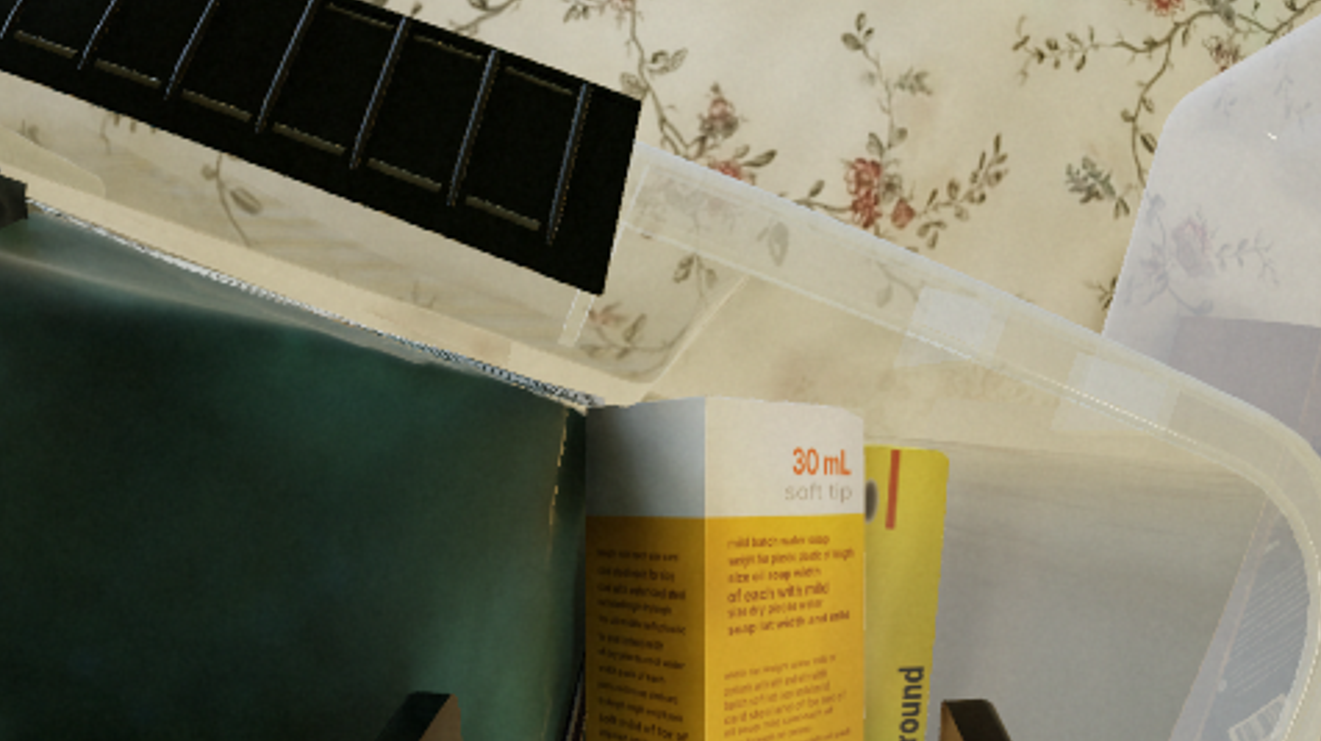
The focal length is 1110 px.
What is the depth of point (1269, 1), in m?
0.419
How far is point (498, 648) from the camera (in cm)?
19.9
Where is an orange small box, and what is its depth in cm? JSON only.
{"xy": [681, 648], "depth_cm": 20.9}
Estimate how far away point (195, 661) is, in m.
0.124
